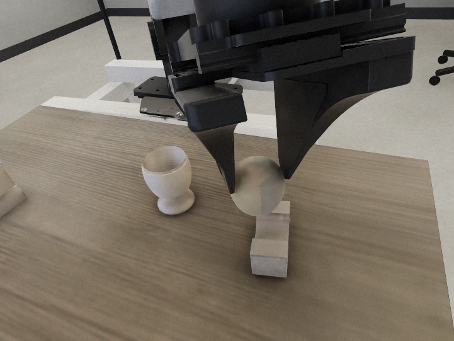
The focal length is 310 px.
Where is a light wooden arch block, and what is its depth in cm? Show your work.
Pixel: (270, 244)
Opposite edges: (255, 238), (288, 239)
Size in the image = √((288 − 255)² + (239 − 238)²) = 33 px
True size ≈ 2.9 cm
Depth = focal length × true size / size in the image = 310 × 2.9 / 33 = 27.2 cm
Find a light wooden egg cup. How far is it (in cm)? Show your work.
Pixel: (167, 185)
Opposite edges: (159, 147), (181, 213)
Size in the image = √((181 − 159)² + (213 − 147)²) = 70 px
True size ≈ 7.2 cm
Depth = focal length × true size / size in the image = 310 × 7.2 / 70 = 31.9 cm
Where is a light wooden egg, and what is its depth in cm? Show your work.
Pixel: (250, 187)
Opposite edges: (253, 216), (263, 156)
Size in the image = √((263 − 253)² + (216 − 156)²) = 61 px
True size ≈ 4.4 cm
Depth = focal length × true size / size in the image = 310 × 4.4 / 61 = 22.4 cm
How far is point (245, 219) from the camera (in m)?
0.316
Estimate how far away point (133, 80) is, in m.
0.748
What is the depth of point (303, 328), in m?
0.230
